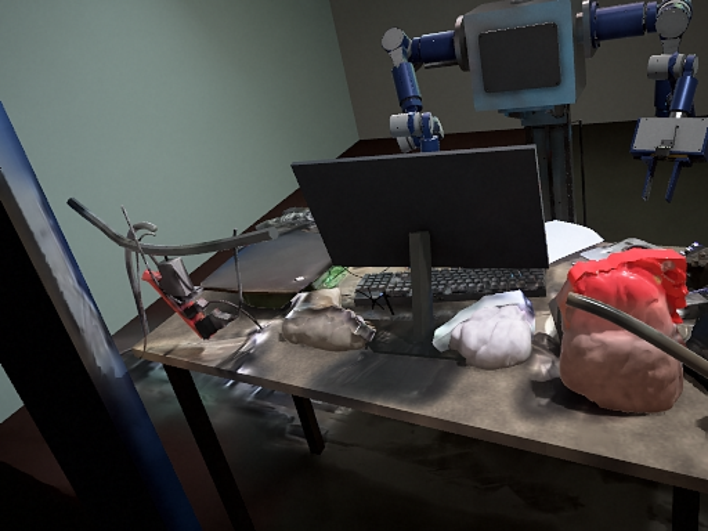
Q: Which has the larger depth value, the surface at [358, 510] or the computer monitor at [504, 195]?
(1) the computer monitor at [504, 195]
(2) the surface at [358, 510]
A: 2
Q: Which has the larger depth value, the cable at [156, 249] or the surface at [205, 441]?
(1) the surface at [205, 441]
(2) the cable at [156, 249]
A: 1
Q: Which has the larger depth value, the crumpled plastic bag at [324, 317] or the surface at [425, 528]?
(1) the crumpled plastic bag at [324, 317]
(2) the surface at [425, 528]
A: 2
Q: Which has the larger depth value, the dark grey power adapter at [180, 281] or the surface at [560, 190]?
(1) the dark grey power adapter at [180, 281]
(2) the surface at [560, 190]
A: 2
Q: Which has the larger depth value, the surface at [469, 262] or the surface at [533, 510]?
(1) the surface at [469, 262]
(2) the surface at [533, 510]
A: 2
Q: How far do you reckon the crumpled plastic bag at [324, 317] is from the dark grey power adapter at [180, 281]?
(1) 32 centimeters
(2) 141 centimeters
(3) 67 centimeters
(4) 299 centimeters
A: 1
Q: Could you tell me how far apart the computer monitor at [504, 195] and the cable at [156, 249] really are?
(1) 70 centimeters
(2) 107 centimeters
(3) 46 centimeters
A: 1
